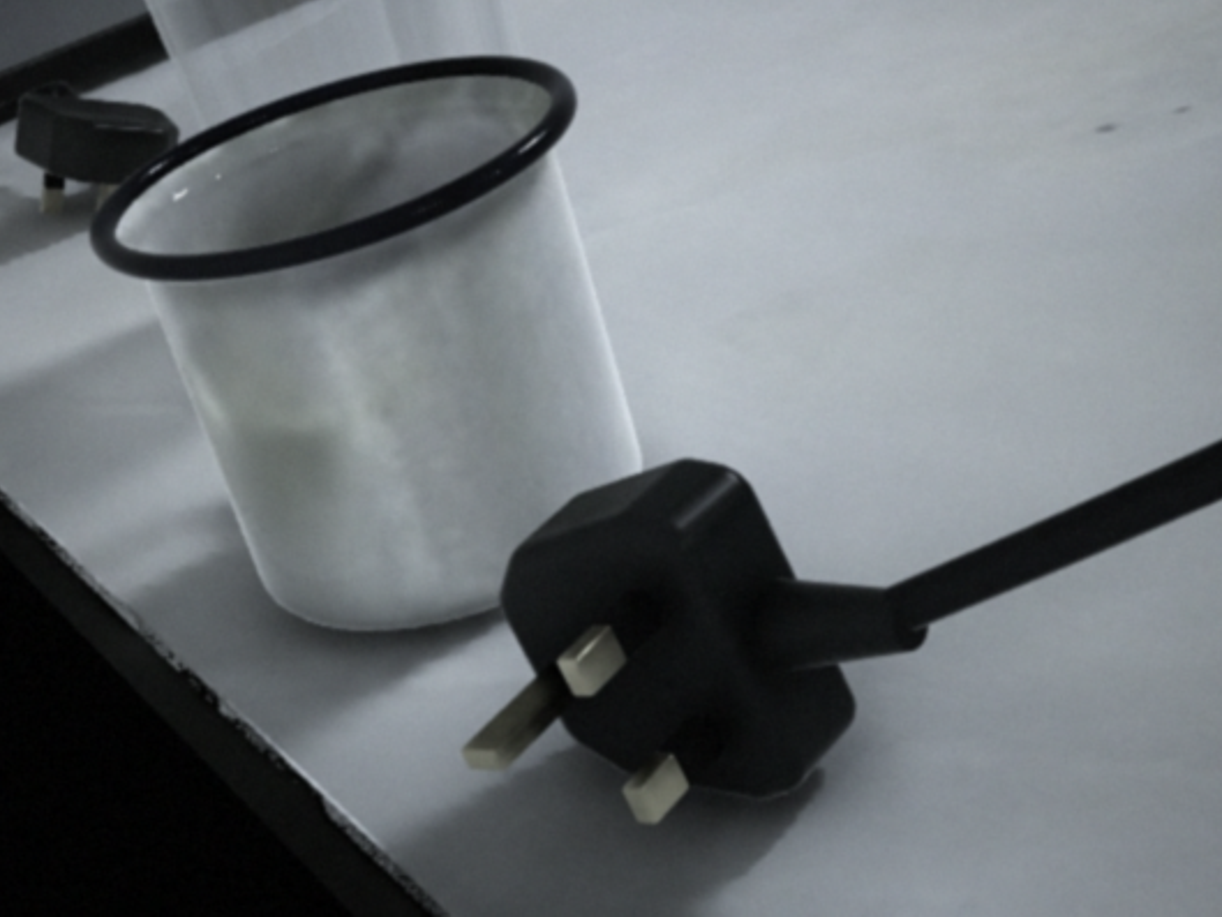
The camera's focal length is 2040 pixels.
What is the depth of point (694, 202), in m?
0.54
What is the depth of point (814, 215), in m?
0.50
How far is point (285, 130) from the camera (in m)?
0.41
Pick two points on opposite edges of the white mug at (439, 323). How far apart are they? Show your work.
Real span ≈ 7.7 cm
Opposite edges: (208, 439), (584, 251)
Apparent span = √((584 − 208)² + (439 − 251)²) = 420 px
